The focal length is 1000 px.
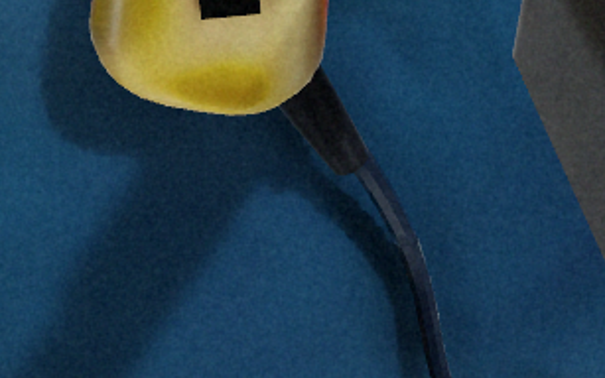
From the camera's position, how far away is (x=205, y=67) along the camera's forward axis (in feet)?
0.393

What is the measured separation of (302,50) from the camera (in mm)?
121

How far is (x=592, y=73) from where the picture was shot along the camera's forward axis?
74 mm

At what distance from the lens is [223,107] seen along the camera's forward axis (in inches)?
4.85

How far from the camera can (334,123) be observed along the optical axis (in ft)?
0.447

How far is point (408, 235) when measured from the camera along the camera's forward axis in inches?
6.23

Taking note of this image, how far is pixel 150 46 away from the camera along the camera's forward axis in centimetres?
11.8

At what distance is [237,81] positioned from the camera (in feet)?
0.398

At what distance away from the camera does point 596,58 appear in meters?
0.073
